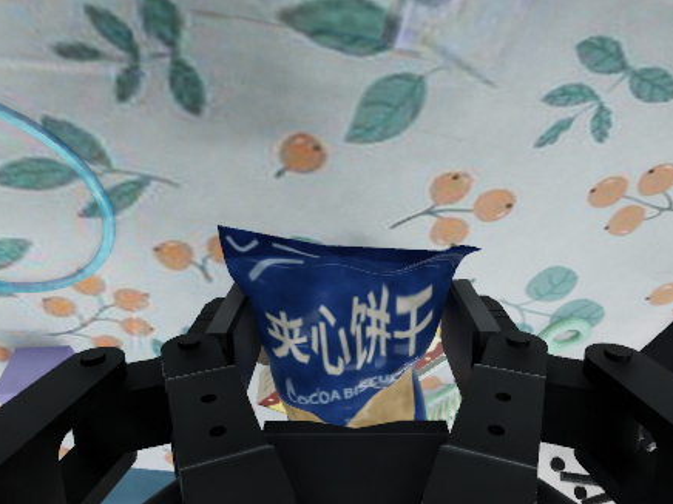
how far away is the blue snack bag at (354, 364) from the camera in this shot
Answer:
Approximately 15.0 centimeters
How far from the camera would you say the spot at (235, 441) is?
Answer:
Approximately 7.6 centimeters
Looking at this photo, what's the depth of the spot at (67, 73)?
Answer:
Approximately 21.5 centimeters
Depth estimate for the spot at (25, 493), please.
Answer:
Approximately 8.5 centimeters
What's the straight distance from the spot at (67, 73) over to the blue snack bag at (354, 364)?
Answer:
Approximately 17.2 centimeters
